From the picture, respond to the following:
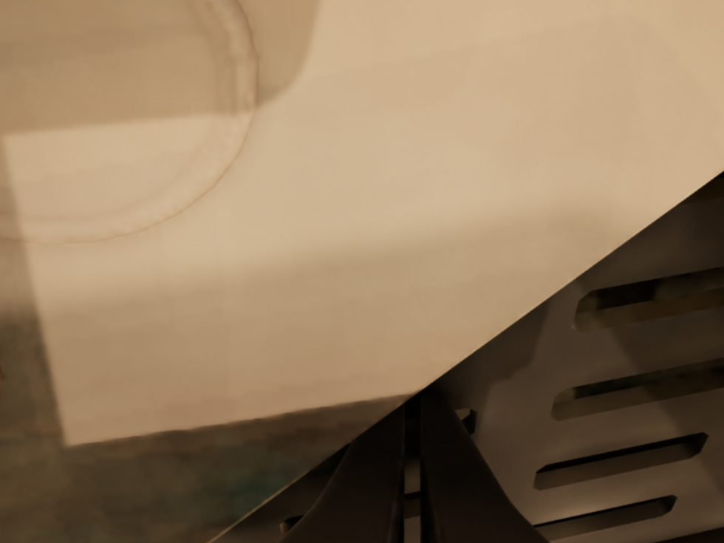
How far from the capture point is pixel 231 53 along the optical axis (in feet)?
0.145

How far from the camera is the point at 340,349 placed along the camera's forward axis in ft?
0.215

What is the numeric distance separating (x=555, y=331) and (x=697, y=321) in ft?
0.070

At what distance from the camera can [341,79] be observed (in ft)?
0.156

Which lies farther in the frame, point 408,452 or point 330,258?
point 408,452

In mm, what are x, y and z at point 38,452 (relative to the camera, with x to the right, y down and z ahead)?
(-27, 15, 67)

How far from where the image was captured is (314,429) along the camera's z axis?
73mm

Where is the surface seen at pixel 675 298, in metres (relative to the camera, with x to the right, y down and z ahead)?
(0.042, 0.004, 0.109)

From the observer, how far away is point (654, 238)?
3.76 inches

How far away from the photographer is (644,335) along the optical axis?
10.9cm

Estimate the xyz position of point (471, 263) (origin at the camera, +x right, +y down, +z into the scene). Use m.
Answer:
(0.008, -0.001, 0.061)

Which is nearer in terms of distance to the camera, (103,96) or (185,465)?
(103,96)

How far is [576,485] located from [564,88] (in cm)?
10.0

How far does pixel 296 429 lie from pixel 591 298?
9.7 cm

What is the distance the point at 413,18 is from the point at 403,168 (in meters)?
0.011

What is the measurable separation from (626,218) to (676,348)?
2.32 inches

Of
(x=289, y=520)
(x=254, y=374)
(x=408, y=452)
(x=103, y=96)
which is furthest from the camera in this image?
(x=289, y=520)

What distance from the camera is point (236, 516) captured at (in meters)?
0.082

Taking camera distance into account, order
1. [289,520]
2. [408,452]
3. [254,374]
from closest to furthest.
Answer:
1. [254,374]
2. [408,452]
3. [289,520]

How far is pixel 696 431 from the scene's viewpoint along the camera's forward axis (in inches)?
5.19

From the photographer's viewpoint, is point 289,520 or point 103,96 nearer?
point 103,96

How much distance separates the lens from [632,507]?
0.154m
